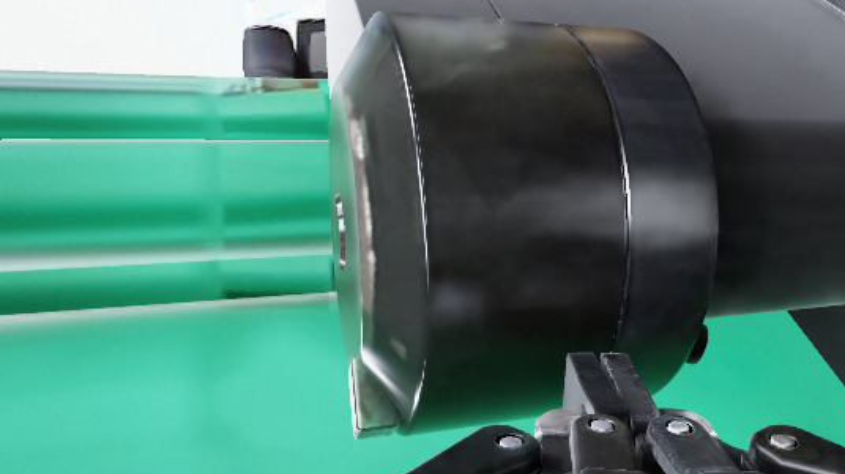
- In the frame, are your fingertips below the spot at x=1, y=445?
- No.
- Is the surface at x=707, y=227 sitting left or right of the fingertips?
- Right.
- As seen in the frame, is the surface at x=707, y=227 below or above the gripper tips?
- Above.
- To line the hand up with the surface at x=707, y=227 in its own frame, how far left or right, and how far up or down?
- Right: 3.8 cm; up: 3.7 cm.
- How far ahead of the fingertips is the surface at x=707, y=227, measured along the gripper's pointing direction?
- 3.2 cm.
